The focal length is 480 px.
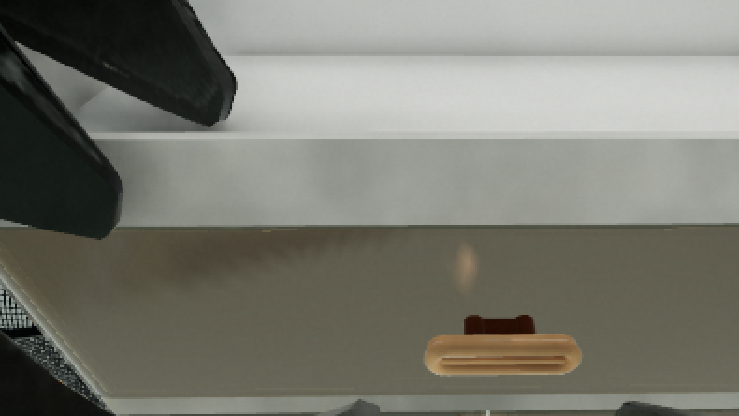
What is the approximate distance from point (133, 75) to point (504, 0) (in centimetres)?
10.4

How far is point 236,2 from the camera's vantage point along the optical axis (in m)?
0.164

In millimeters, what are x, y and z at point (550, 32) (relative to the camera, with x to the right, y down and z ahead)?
(60, -56, 152)

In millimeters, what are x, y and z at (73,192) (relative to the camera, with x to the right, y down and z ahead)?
(-41, -2, 79)

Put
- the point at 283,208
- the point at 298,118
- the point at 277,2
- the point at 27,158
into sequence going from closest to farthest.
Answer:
the point at 27,158 → the point at 283,208 → the point at 298,118 → the point at 277,2

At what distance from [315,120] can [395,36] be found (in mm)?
52

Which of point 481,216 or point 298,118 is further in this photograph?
point 298,118

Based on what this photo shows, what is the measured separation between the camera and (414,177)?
0.089 meters

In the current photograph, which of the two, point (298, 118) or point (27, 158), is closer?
point (27, 158)

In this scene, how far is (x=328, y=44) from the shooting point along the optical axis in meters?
0.166

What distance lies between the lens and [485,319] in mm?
108

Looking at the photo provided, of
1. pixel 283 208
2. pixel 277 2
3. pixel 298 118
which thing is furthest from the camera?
pixel 277 2

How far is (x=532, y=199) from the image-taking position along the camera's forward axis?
8.8cm

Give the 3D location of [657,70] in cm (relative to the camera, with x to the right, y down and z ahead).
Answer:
(9.1, -4.3, 14.0)

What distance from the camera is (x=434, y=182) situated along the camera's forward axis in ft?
0.292

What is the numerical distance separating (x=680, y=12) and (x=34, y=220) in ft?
0.561

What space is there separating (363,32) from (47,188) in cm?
10.9

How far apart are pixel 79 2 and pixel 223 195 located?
48mm

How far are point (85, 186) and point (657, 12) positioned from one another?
15.7 cm

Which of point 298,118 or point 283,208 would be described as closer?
point 283,208

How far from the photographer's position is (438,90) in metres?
0.139

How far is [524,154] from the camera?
83 millimetres

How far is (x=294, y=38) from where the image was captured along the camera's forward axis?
0.167m
